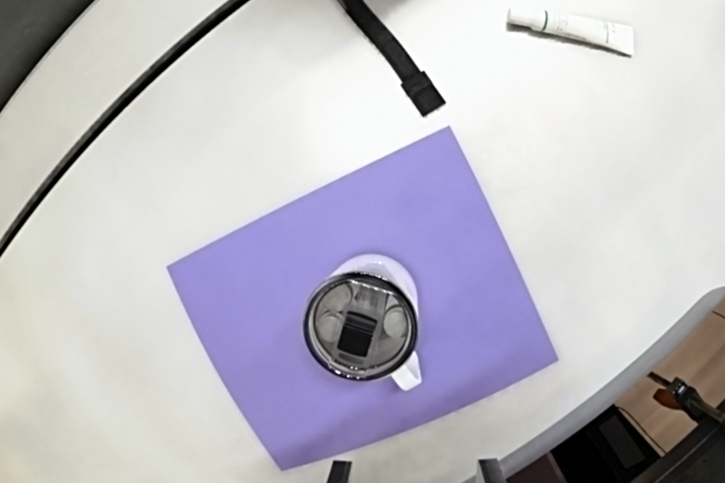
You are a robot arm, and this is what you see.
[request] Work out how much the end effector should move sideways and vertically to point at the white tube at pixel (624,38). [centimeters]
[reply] right: 22.7 cm, up: 29.2 cm
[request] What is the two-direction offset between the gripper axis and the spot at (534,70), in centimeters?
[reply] right: 12.4 cm, up: 25.2 cm
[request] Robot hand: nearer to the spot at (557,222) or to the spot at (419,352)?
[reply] the spot at (419,352)
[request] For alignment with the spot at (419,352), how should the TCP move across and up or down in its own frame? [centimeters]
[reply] right: 0.9 cm, down: 2.4 cm
